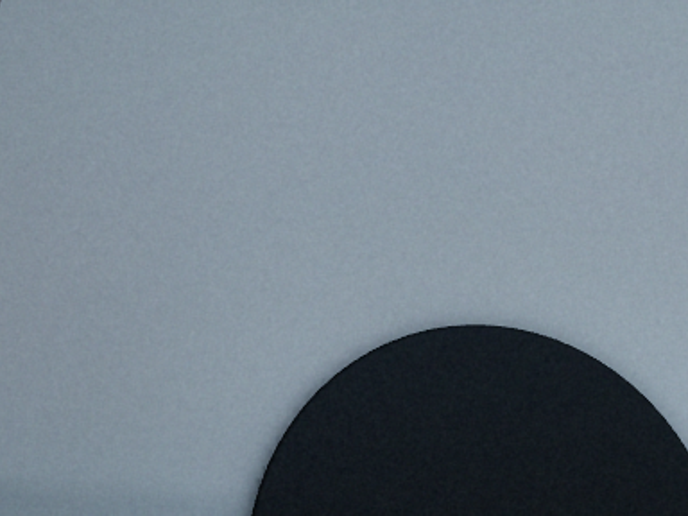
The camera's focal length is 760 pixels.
Seen from the camera, of point [201, 110] and point [679, 470] the further one is point [201, 110].
Measured from the camera, point [292, 430] is 34.8 cm away.
The real-world distance between point [292, 430] and point [679, 470] is approximately 17.6 cm.
The depth of point [86, 206] is 39.9 cm.
The z-distance from the camera to point [86, 235] is 39.3 cm.
The distance from the camera to point [255, 215] is 39.6 cm.
Relative to the camera, point [506, 323] sits at a depth of 37.3 cm.
